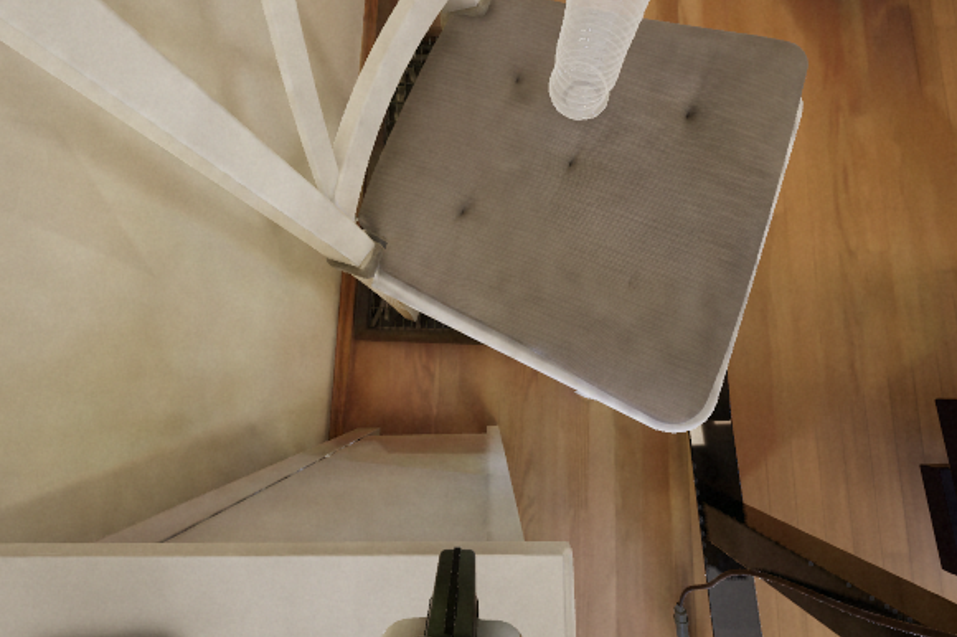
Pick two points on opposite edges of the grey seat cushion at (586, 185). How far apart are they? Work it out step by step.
Physical span ~ 40.5 cm
Endpoints: (396, 122), (760, 243)
Span in pixels = sqrt((760 - 396)**2 + (243 - 122)**2) = 384 px
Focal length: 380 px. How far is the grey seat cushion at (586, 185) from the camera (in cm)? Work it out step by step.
Distance = focal length * physical span / span in pixels = 380 * 40.5 / 384 = 40.1 cm
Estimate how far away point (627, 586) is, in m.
0.788
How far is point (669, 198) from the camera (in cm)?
39.2
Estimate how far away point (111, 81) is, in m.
0.173
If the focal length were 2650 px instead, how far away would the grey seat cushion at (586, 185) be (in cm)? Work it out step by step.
Distance = focal length * physical span / span in pixels = 2650 * 40.5 / 384 = 279.5 cm
